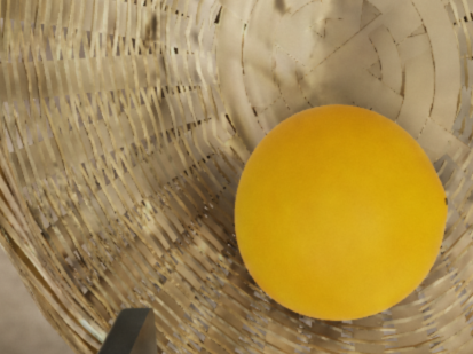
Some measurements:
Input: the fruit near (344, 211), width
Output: 55 millimetres
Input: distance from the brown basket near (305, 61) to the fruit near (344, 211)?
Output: 60 millimetres
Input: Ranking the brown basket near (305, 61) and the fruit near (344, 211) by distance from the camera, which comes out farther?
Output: the brown basket
